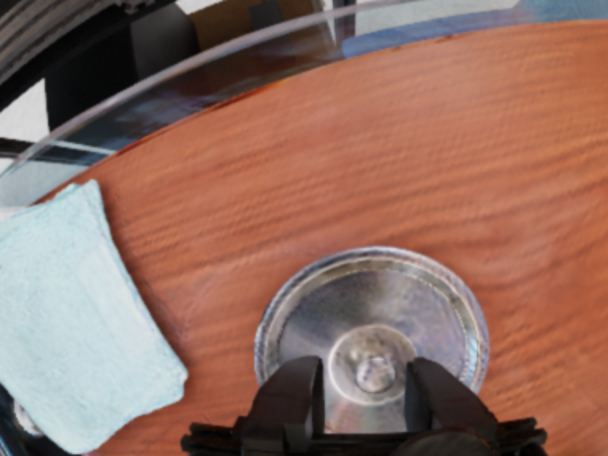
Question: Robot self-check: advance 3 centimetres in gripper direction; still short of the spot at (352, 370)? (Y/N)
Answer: N

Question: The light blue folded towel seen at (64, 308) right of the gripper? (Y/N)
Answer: N

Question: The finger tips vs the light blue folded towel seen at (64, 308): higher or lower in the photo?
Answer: lower

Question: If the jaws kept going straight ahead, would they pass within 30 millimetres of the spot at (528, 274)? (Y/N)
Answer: N

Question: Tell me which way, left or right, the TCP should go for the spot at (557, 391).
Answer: right

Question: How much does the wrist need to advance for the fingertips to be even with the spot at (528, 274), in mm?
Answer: roughly 17 millimetres

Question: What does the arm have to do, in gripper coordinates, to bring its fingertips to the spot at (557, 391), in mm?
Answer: right 98 millimetres, down 24 millimetres and forward 18 millimetres

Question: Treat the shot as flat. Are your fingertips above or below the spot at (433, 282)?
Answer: below

